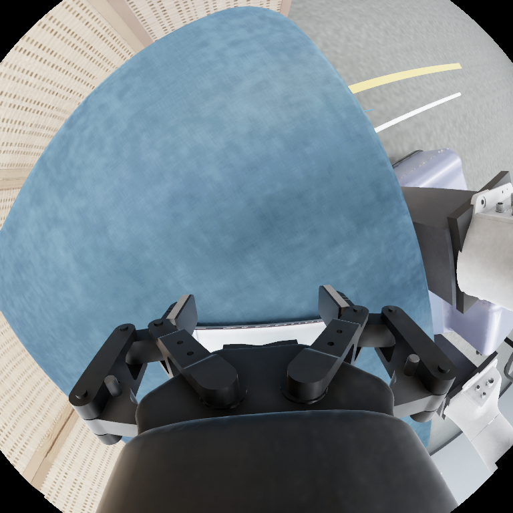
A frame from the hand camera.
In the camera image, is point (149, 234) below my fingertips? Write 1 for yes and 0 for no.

0.

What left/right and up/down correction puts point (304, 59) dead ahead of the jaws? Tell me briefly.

5.1 cm to the right and 22.6 cm up.

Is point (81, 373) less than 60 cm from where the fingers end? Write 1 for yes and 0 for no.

1

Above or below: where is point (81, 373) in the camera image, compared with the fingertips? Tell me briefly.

Point (81, 373) appears below the fingertips in the camera image.

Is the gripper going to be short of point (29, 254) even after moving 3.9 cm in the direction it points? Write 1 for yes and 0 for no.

1

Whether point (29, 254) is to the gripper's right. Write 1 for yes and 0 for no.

0

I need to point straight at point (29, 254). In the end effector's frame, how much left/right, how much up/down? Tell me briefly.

You'd move 34.1 cm to the left and 2.0 cm up.

